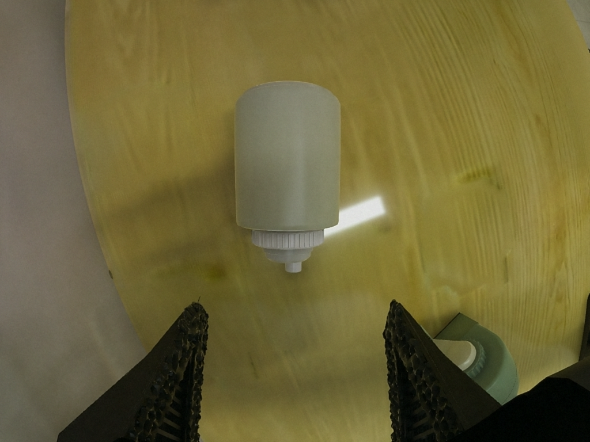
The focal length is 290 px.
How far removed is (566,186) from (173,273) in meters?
0.378

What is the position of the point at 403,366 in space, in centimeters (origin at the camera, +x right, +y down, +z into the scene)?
(4.2, 5.7, 9.8)

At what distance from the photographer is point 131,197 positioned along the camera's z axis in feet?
0.593

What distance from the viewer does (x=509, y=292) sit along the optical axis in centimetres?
21.1

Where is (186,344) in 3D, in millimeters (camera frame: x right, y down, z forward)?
(-38, 43, 90)

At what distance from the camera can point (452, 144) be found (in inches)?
7.56

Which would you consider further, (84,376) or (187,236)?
(187,236)

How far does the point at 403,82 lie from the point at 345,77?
44 mm

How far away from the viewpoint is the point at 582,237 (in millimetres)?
214

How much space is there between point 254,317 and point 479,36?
1.002 feet

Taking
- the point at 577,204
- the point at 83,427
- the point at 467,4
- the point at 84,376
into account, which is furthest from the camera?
the point at 577,204

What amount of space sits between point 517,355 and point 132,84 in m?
0.438

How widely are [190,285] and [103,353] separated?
0.080m

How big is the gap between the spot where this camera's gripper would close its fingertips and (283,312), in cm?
8.9

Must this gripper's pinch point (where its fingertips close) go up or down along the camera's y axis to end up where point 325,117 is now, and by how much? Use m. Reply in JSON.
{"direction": "up", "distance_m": 0.080}

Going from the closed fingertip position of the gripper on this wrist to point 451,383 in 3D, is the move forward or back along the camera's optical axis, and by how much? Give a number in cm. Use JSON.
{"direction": "back", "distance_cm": 4.8}

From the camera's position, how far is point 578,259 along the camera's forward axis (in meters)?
0.217

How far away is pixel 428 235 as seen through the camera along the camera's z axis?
0.198 m

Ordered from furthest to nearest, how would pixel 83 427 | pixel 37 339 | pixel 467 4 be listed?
pixel 467 4 → pixel 37 339 → pixel 83 427

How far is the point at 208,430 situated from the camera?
205 millimetres

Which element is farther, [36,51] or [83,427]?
[36,51]

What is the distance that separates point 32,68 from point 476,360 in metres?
0.367

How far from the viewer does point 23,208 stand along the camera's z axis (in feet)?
0.369

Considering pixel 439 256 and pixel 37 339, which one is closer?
pixel 37 339

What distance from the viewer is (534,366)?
8.98 inches

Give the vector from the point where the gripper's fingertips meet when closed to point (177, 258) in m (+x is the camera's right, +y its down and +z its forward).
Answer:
(-0.082, -0.012, 0.075)

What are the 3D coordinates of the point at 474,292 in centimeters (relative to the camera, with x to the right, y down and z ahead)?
(15.3, 6.1, 20.7)
